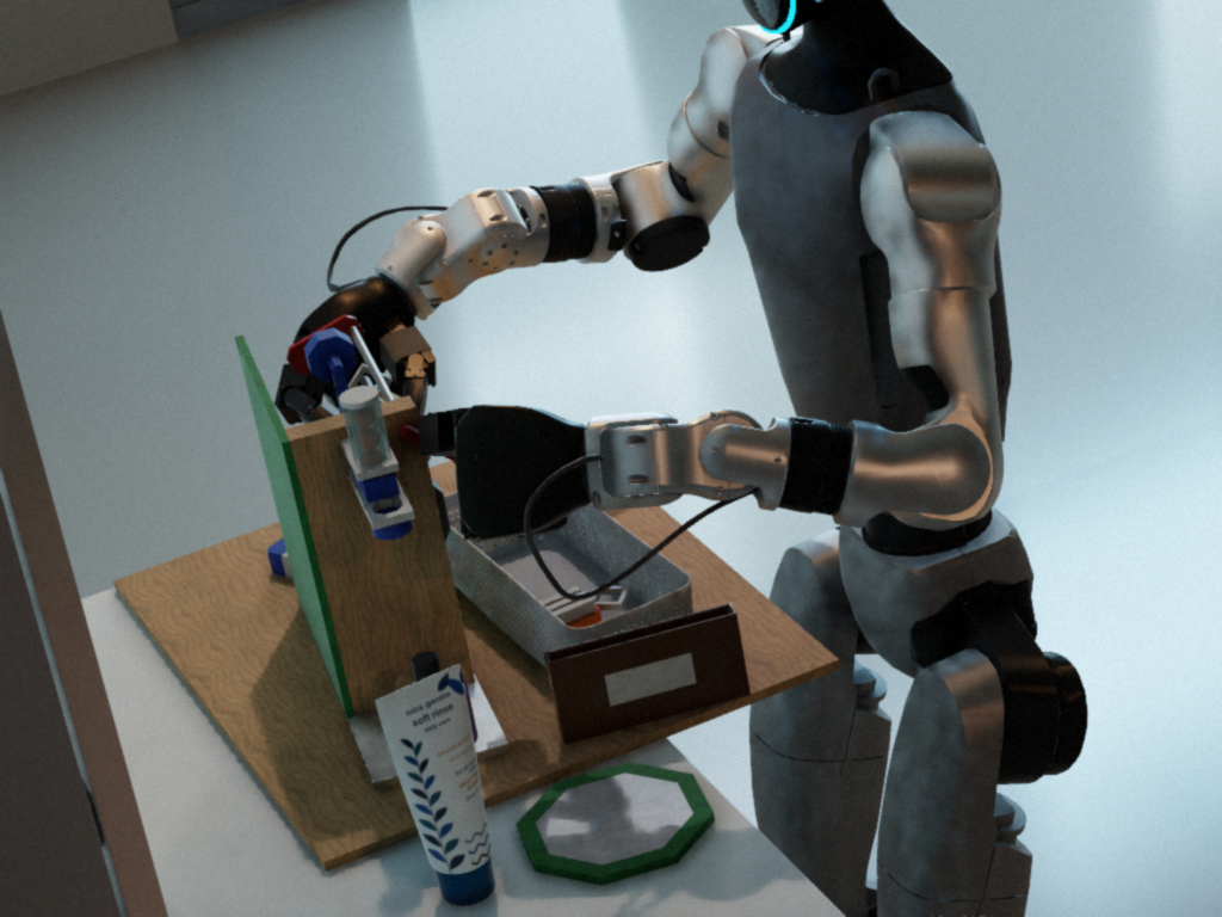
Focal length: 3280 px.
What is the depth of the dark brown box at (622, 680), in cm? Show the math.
True span ~ 13.1 cm
Edges: (552, 699), (742, 648)
Apparent span = sqrt((742 - 552)**2 + (699 - 648)**2) = 197 px
Distance from the camera = focal length * true span / apparent span = 3280 * 13.1 / 197 = 218.1 cm
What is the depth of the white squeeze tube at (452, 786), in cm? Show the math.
True span ~ 4.9 cm
Edges: (405, 796), (480, 781)
Apparent span = sqrt((480 - 405)**2 + (796 - 781)**2) = 76 px
Distance from the camera = focal length * true span / apparent span = 3280 * 4.9 / 76 = 211.5 cm
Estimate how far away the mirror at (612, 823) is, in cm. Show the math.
True span ~ 12.1 cm
Edges: (525, 849), (705, 797)
Apparent span = sqrt((705 - 525)**2 + (849 - 797)**2) = 187 px
Distance from the camera = focal length * true span / apparent span = 3280 * 12.1 / 187 = 212.2 cm
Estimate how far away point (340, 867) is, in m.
2.117
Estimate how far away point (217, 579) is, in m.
2.480
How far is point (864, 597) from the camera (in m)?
2.383
